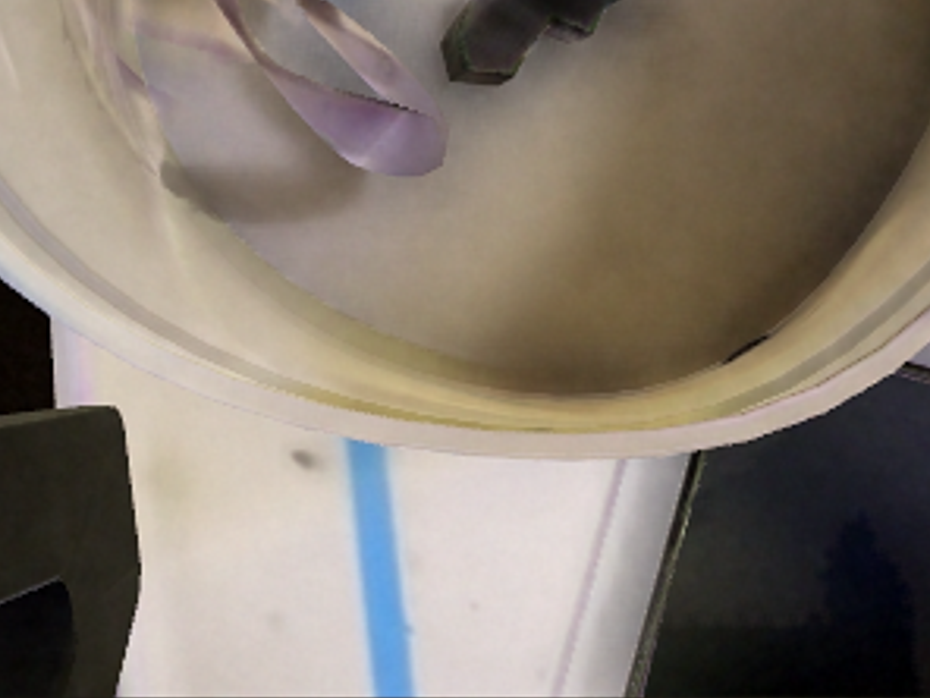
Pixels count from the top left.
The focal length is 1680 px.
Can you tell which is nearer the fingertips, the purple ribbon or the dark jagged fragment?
the purple ribbon
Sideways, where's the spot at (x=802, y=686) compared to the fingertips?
right: 0.017 metres
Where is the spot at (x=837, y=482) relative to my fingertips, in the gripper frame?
right: 0.022 metres, then down: 0.054 metres, then forward: 0.107 metres
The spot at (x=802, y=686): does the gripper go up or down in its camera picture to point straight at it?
down
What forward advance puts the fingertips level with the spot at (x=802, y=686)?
0.092 metres
